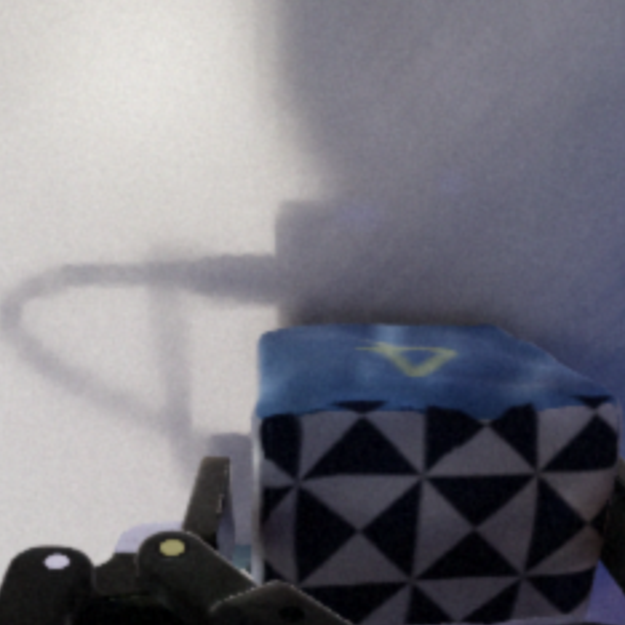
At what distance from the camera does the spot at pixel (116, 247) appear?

I'd say 20cm.

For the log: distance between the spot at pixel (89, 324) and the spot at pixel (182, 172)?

Estimated: 6cm.

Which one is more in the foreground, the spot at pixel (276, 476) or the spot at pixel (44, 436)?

The spot at pixel (276, 476) sits closer.

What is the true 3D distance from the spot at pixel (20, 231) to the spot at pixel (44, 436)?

Roughly 7cm.

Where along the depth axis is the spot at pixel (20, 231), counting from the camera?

Approximately 20cm.

